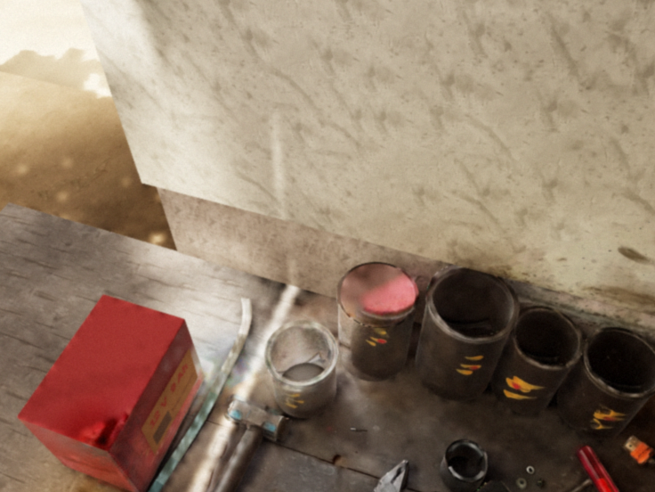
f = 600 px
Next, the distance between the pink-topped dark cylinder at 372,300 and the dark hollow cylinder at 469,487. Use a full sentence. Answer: Between the pink-topped dark cylinder at 372,300 and the dark hollow cylinder at 469,487, the distance is 0.28 m.
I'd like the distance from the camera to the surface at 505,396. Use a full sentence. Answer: The camera is separated from the surface at 505,396 by 0.89 m.
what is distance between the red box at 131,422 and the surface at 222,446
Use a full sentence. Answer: The distance from the red box at 131,422 to the surface at 222,446 is 0.18 m.
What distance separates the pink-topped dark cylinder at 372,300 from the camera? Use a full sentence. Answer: The pink-topped dark cylinder at 372,300 has a depth from the camera of 0.82 m.
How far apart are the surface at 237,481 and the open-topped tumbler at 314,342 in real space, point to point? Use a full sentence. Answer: distance from the surface at 237,481 to the open-topped tumbler at 314,342 is roughly 0.22 m
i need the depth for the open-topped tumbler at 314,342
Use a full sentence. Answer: The open-topped tumbler at 314,342 is at a depth of 0.90 m.
